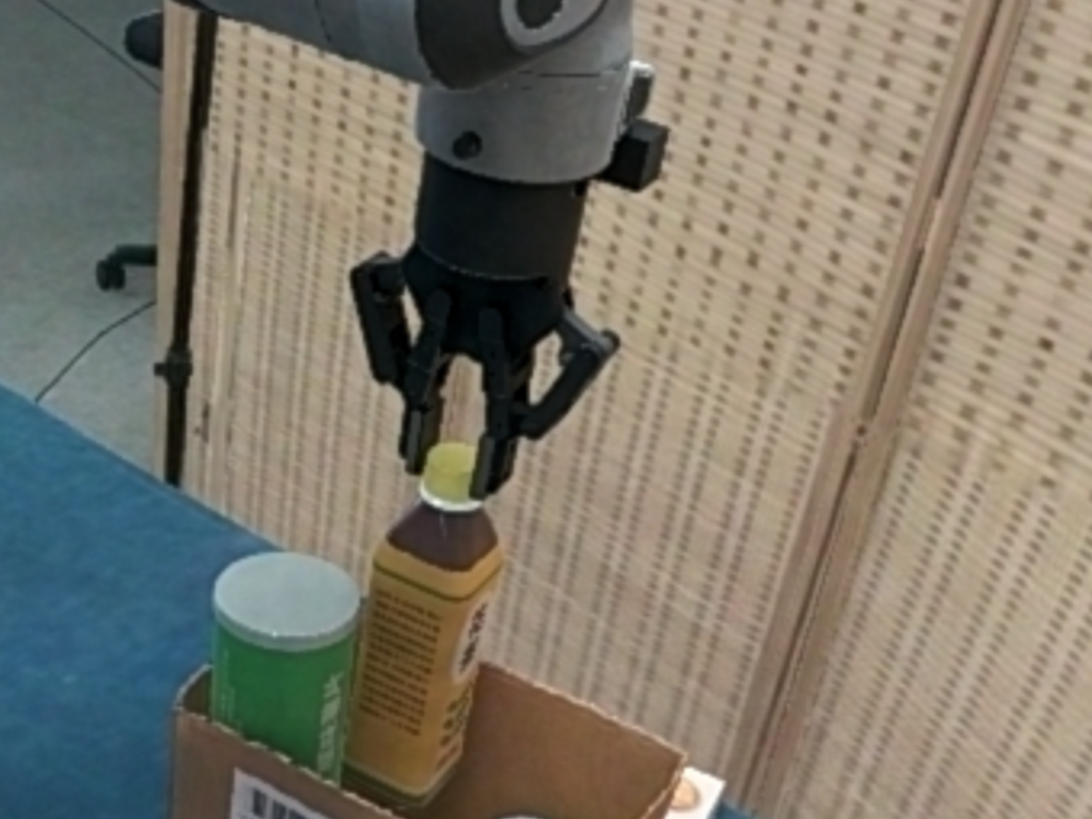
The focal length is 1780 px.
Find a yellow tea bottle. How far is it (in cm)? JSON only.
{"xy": [403, 676], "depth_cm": 94.0}
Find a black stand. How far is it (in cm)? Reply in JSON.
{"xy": [191, 210], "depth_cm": 190.2}
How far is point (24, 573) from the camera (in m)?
1.264
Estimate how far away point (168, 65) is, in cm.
216.1
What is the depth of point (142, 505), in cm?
134.6
